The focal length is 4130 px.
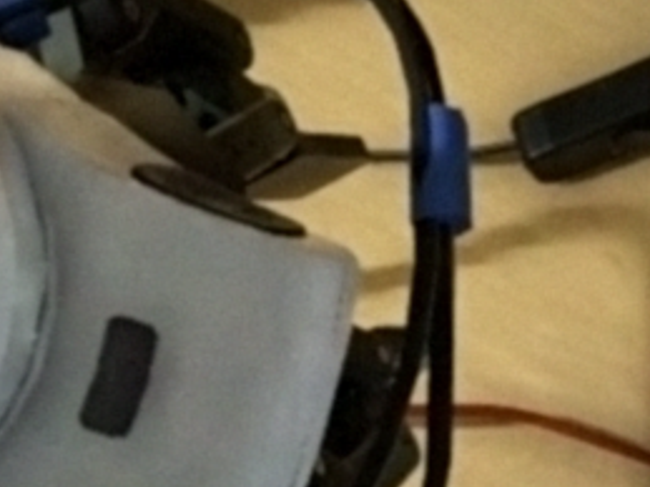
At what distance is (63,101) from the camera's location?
74.2 centimetres

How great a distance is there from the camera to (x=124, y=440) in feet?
2.371

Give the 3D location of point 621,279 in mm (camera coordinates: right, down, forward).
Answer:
(76, 9, 1063)

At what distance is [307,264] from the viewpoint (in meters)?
0.715

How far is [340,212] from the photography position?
110.2 centimetres

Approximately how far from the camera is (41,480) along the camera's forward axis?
2.385 ft

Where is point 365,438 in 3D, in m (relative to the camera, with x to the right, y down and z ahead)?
(0.008, 0.041, 0.868)

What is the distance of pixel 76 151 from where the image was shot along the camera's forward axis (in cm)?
72.2

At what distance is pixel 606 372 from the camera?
105.6cm

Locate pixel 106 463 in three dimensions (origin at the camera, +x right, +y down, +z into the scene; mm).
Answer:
(-38, 38, 724)

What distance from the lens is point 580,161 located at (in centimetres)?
107.0

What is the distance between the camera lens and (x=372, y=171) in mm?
1102
